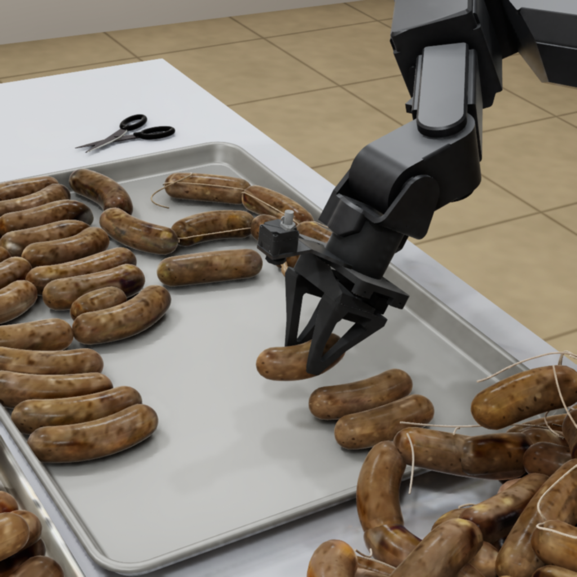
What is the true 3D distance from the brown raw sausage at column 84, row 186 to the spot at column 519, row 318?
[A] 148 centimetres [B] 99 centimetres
A
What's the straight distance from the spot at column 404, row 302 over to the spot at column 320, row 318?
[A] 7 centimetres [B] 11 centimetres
A
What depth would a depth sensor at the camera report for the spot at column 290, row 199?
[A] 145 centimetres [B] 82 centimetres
A
